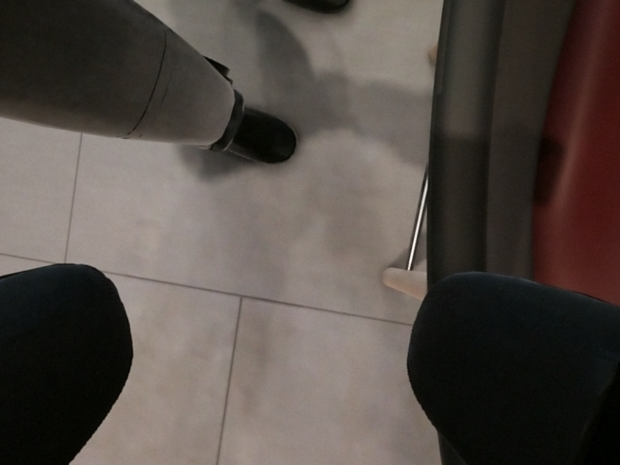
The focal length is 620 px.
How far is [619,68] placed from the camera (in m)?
0.280

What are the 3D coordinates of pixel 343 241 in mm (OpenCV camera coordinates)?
(51, 13, 936)

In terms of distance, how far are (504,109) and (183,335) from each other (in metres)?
0.859

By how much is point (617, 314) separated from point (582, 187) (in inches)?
9.55

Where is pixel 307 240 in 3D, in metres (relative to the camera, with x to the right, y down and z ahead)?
(-0.004, 0.012, 0.944)

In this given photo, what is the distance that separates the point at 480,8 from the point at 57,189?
3.237 feet

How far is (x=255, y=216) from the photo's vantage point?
955mm

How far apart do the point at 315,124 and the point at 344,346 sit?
0.338 meters

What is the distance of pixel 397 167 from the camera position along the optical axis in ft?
3.020

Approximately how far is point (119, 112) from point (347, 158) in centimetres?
58.5

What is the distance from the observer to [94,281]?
3.04 inches

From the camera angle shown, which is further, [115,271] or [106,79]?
[115,271]

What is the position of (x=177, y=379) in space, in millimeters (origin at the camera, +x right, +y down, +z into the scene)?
(-211, 233, 982)

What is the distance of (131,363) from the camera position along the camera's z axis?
83mm

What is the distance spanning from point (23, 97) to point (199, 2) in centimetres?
70.1

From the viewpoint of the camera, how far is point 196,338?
97.5 cm

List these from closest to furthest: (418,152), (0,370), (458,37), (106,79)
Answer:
(0,370)
(458,37)
(106,79)
(418,152)

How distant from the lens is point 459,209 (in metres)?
0.124

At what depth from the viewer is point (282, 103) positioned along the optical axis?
37.14 inches

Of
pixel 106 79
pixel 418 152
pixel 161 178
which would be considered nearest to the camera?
pixel 106 79

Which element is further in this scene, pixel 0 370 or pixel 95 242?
pixel 95 242

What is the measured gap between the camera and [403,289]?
715 millimetres

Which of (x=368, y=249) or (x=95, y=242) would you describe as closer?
(x=368, y=249)
